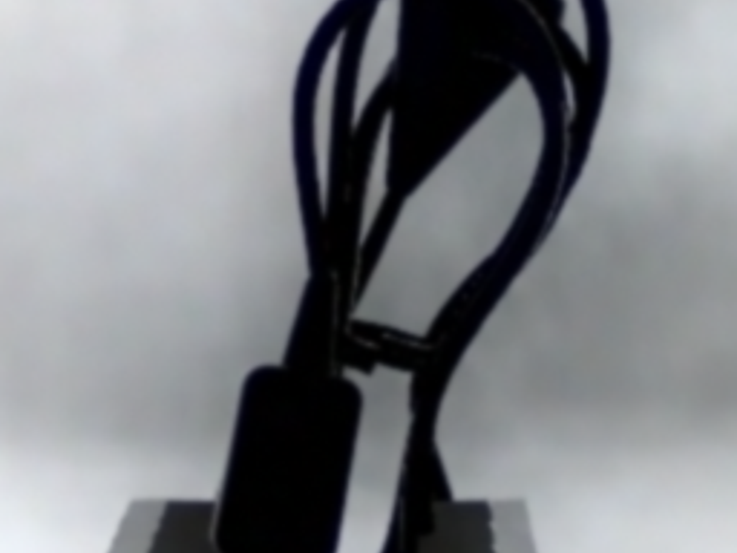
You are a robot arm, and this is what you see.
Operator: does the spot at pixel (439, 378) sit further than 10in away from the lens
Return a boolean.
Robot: False
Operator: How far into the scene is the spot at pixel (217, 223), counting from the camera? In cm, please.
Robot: About 19cm from the camera.
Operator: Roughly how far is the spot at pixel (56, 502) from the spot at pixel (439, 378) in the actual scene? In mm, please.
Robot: I'd say 77mm.
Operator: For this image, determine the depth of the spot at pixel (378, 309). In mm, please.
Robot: Estimated at 194mm.
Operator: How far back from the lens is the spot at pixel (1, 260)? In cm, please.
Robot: 19cm, roughly.
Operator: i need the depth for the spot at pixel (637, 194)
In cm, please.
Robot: It's 19cm away.
